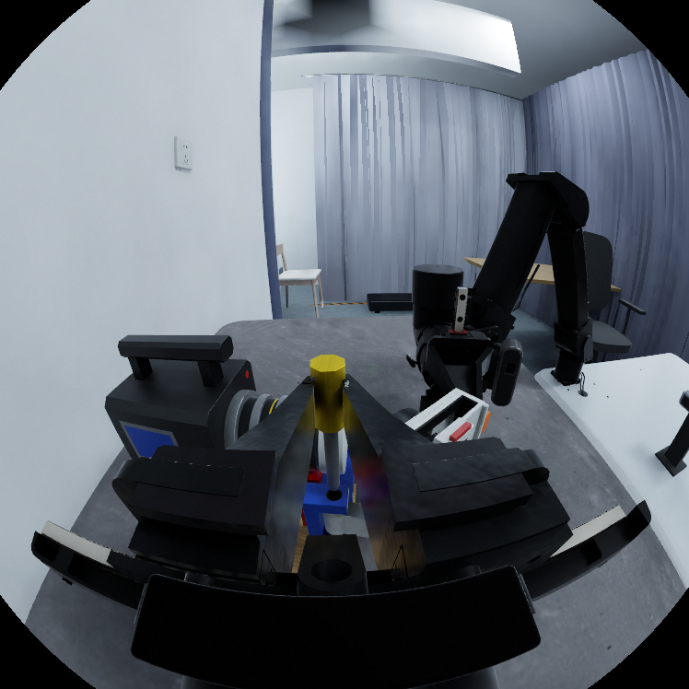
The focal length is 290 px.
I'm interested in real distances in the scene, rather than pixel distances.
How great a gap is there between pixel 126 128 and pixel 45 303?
366 mm

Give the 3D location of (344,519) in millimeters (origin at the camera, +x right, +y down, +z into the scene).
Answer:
(0, 106, 155)

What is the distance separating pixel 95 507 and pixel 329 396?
1.359 feet

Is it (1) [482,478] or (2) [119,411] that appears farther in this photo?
(2) [119,411]

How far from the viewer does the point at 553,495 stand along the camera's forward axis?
42 millimetres

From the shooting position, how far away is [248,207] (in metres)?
1.125

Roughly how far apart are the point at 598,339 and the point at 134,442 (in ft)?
6.875

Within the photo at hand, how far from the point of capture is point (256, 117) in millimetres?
1084

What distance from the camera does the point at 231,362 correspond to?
8.60 inches

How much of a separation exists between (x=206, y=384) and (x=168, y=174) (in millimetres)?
624

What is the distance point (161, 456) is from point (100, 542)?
0.381 metres

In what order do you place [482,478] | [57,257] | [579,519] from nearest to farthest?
1. [482,478]
2. [579,519]
3. [57,257]

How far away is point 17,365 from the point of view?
0.196 metres

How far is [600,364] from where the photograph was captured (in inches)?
21.22

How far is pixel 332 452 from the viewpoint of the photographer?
5.29 inches

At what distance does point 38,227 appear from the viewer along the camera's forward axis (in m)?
0.210

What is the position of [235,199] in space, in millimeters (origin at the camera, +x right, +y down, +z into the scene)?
(-415, -553, 968)

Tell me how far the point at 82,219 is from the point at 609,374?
109.3 cm

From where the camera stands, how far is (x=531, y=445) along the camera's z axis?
0.368 m

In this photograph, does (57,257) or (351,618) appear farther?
(57,257)

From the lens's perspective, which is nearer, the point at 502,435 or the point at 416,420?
the point at 416,420

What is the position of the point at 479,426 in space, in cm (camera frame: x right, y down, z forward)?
(8.6, 5.2, 16.9)

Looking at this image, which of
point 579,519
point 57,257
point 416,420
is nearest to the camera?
point 416,420
